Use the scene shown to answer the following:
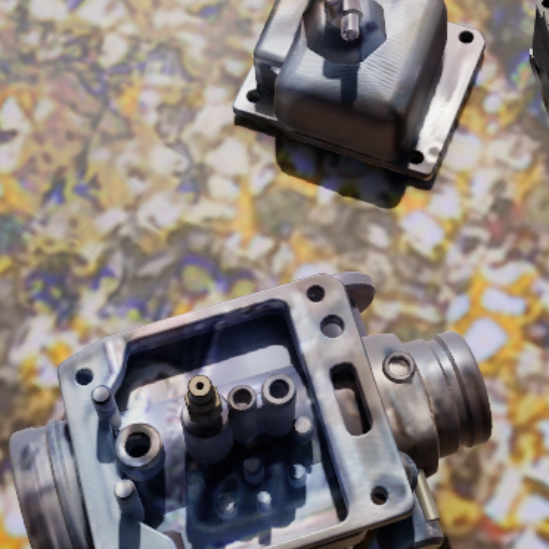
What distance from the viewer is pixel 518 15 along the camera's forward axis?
16.21 inches

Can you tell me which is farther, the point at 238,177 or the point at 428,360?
the point at 238,177

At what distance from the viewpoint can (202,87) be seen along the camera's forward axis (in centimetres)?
40.1

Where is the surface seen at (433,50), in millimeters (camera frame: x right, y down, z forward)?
(50, -70, 383)

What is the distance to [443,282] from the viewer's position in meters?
0.371

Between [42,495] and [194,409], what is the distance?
0.046 meters

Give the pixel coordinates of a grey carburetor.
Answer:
(179, 446)

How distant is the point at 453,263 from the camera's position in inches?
14.72

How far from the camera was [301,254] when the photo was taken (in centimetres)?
37.6

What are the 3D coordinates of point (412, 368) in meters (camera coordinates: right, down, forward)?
(0.032, 0.022, 0.283)

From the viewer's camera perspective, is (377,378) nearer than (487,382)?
Yes

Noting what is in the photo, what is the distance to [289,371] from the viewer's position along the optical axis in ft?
0.940

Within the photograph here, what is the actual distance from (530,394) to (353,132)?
0.315 ft

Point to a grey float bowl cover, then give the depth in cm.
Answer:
(388, 76), 37.2 cm

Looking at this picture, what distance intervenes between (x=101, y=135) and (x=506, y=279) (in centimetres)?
13.6

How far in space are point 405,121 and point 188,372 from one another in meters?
0.123

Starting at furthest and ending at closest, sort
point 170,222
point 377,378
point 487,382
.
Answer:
1. point 170,222
2. point 487,382
3. point 377,378

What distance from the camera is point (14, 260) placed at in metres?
0.376

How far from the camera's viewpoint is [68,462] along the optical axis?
0.276 metres
